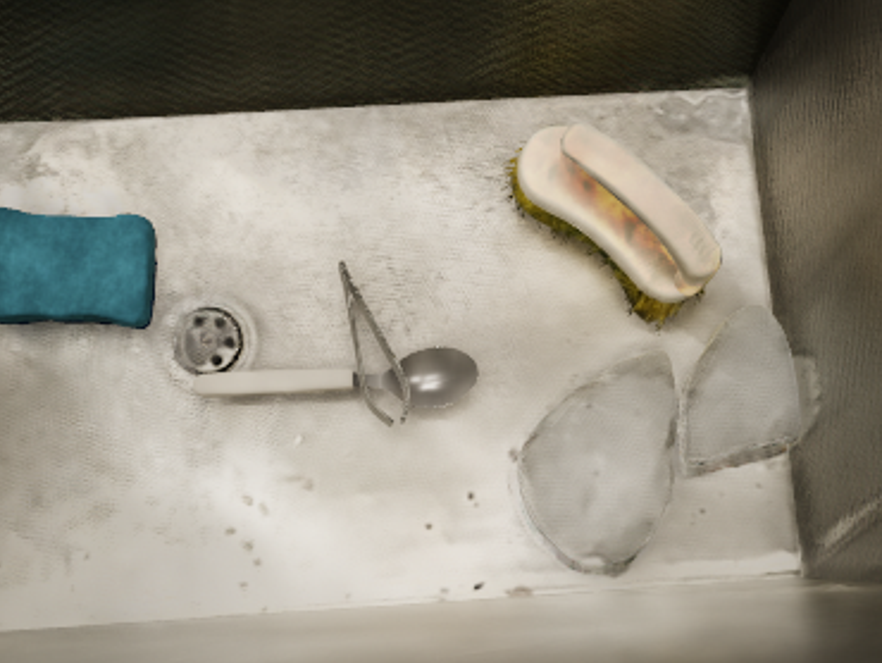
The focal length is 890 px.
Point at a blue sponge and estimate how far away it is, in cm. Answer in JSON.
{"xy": [60, 251], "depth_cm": 56.3}
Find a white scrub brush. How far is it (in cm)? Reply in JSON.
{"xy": [599, 175], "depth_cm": 52.3}
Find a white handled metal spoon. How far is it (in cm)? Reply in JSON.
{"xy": [346, 382], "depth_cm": 56.4}
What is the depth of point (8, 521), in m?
0.566
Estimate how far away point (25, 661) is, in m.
0.381
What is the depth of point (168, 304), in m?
0.588
